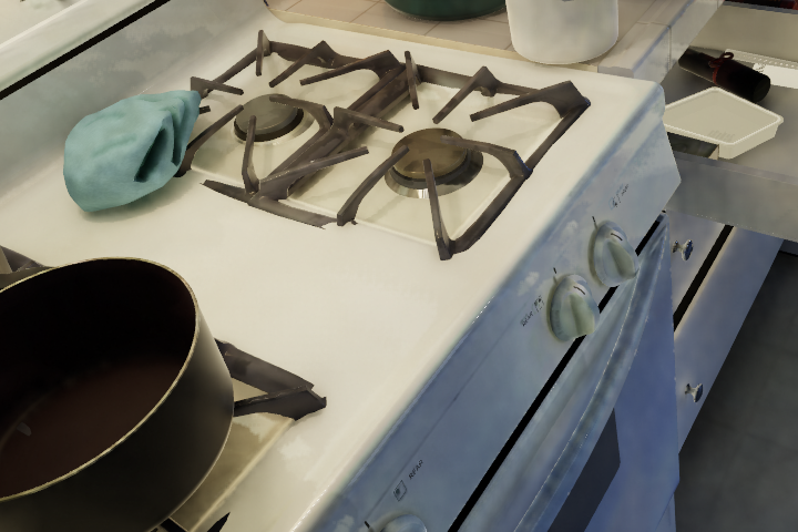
Prompt: Give the 3D distance separating the burner grate at [374, 110] and the stove knob at [582, 310]. Roughly is fine.
Response: The stove knob at [582, 310] lies at a distance from the burner grate at [374, 110] of about 0.33 metres.

Prompt: Teleop here, how wide is the stove knob at [582, 310] so I can set the jaws? Roughly is fine.
Response: The real-world width of the stove knob at [582, 310] is close to 0.04 metres.

Prompt: How far are the teal cloth at [155, 125] and the grate at [331, 60] from each other? Roughly is fine.
Response: Straight-line distance, the teal cloth at [155, 125] to the grate at [331, 60]: 0.27 metres.

